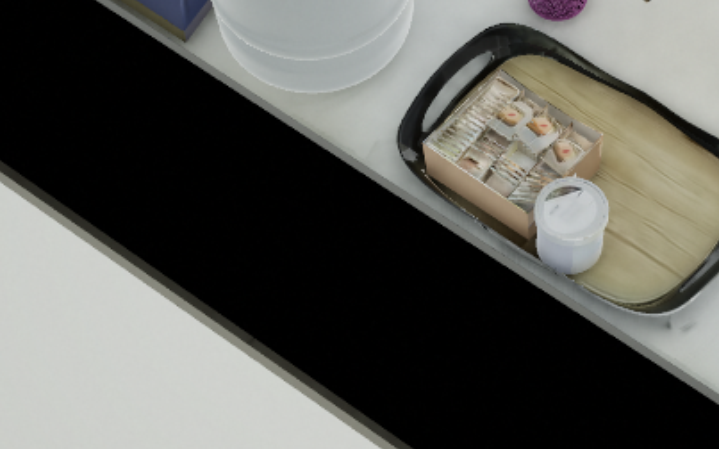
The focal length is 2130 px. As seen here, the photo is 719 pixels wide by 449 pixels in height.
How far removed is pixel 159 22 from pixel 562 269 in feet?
2.16

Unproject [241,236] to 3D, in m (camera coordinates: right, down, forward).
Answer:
(-0.181, 0.018, 3.283)

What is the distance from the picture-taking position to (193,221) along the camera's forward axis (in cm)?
338.1

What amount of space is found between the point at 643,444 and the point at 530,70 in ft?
1.72

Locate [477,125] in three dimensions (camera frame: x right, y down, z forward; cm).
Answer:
(14.8, -12.5, 268.6)

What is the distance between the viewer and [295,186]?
9.805 feet

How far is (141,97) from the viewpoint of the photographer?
10.254 ft

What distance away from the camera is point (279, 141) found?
2.91 meters

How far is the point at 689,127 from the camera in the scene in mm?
2732

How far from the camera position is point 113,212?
361.6 centimetres

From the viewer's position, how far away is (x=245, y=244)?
10.834 feet

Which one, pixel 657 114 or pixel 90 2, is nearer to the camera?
pixel 657 114

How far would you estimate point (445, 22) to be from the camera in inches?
112.49

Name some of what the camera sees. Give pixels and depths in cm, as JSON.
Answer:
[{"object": "white jar", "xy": [562, 259], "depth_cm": 261.5}]

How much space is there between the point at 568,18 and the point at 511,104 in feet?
0.67

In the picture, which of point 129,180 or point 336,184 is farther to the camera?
point 129,180

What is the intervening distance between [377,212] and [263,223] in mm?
357

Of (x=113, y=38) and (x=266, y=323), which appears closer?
(x=113, y=38)
